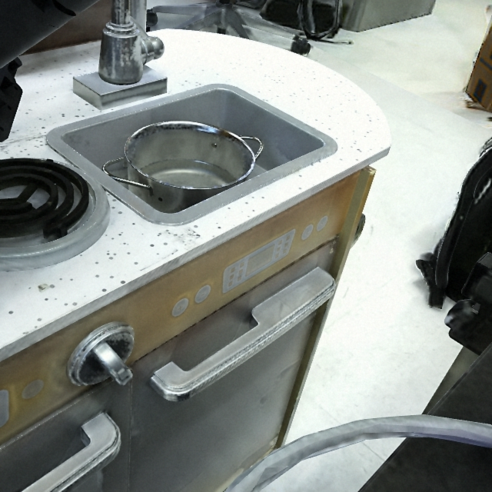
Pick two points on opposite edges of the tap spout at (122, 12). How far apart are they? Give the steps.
Physical size ≈ 1.9 cm
Edge pixels: (110, 12), (129, 12)
Apparent size = 129 − 110 = 19 px
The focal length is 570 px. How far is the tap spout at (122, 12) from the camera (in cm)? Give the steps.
Depth = focal length × physical size / apparent size = 570 × 1.9 / 19 = 57.0 cm
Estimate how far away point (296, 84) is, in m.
0.725
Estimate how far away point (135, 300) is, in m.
0.428
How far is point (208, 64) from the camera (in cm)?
73.5
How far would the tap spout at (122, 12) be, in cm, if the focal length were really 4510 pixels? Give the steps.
Depth = focal length × physical size / apparent size = 4510 × 1.9 / 19 = 451.0 cm
